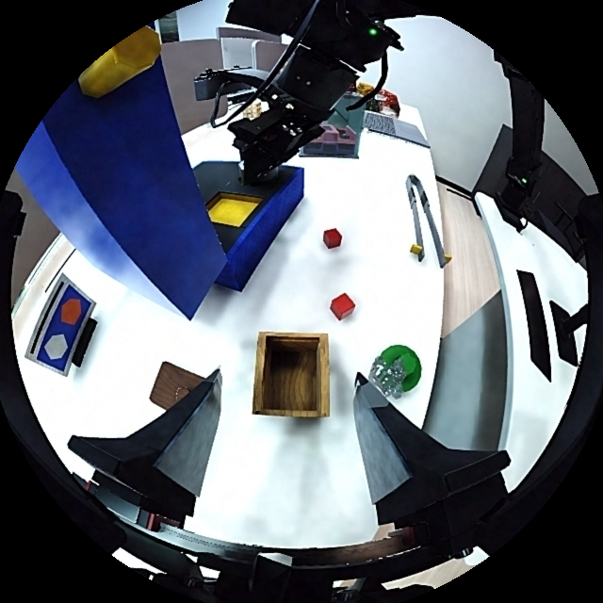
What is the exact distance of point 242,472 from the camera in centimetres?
12.1

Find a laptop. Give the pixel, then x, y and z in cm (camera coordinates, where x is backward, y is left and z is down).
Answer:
(382, 122), at (-52.6, -27.0, -60.0)

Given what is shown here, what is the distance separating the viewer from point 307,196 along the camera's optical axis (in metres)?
0.278

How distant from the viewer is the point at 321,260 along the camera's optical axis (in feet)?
0.715

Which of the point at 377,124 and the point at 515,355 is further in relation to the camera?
the point at 377,124

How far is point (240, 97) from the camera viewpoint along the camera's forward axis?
811 millimetres

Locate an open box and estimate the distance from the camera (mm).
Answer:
[285,375], 156 mm

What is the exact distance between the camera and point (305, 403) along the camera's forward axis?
146 millimetres

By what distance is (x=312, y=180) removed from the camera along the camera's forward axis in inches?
11.90

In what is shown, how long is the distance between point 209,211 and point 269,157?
0.086 meters

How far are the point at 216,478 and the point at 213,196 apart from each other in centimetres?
26.3

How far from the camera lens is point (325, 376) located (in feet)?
0.418

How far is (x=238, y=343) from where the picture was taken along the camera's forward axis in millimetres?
173

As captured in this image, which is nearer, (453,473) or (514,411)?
(453,473)

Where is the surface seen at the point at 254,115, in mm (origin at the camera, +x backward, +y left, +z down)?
(-560, 164, -654)

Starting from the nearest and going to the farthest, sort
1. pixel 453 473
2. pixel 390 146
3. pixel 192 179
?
1. pixel 453 473
2. pixel 192 179
3. pixel 390 146

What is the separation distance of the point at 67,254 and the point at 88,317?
241mm

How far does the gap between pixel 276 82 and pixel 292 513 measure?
335mm

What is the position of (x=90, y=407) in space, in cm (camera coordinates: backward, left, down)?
(-12.9, 21.5, 10.8)

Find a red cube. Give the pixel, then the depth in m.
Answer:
(339, 309), 0.173 m
